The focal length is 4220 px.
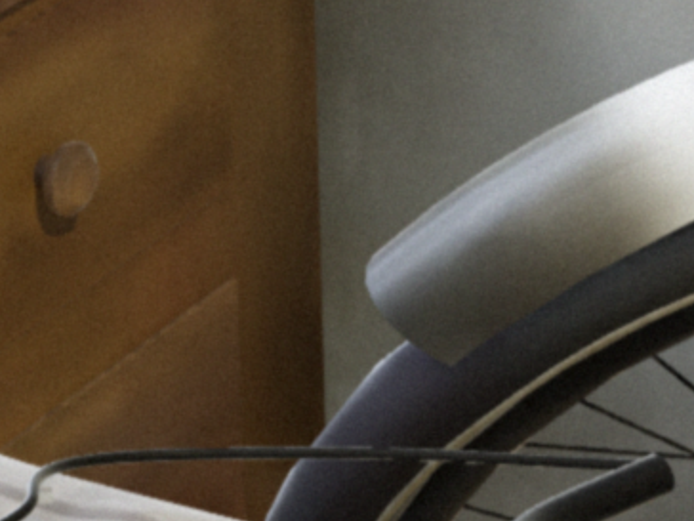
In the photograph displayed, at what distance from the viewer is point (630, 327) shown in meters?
1.898

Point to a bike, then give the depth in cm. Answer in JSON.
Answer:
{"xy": [618, 268], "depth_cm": 188.1}

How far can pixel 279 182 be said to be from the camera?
8.184 feet

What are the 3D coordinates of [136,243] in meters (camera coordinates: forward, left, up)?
(2.365, 0.118, 0.010)

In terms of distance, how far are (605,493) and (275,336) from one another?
965 mm

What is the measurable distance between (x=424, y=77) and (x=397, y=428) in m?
0.649

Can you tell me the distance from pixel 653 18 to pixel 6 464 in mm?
939

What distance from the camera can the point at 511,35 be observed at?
252.0 centimetres

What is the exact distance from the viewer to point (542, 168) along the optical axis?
73.36 inches

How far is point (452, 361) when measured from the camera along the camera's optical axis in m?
1.918

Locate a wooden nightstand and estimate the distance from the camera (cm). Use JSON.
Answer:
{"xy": [105, 86], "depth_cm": 230.1}

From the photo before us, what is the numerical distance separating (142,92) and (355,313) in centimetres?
37.1

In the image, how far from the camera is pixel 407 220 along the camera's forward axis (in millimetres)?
2613

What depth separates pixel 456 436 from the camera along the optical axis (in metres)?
1.943

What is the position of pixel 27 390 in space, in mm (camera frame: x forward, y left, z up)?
(2307, 174, -71)

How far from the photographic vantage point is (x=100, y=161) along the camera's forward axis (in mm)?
2313
